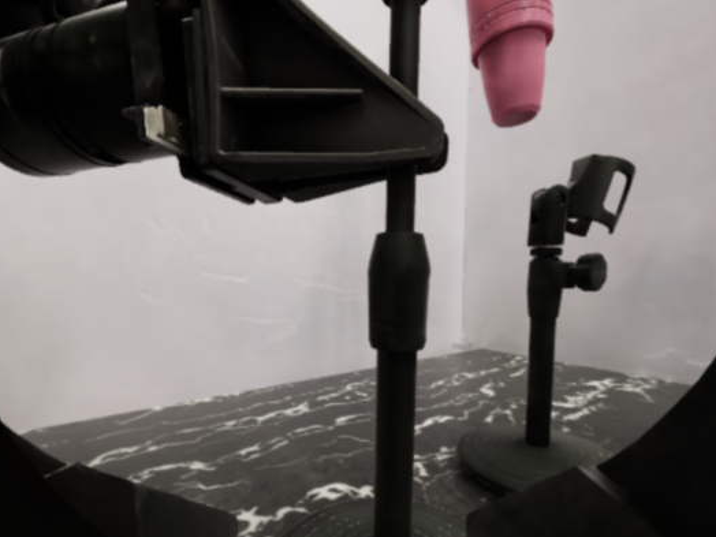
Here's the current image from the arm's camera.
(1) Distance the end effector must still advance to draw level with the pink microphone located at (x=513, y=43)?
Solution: 5.8 cm.
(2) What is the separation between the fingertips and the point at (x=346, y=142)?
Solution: 12.0 cm.
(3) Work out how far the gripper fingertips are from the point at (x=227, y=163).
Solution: 11.4 cm.
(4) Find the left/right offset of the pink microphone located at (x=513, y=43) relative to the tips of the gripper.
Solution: Right by 5.8 cm.
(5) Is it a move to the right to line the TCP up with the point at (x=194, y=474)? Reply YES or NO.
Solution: NO.
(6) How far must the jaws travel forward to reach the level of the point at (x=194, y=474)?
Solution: 14.9 cm.
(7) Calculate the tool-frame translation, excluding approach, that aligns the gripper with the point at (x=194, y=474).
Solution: Left by 11.4 cm; down by 8.5 cm.
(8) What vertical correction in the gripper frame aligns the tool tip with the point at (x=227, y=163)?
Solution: Up by 9.7 cm.
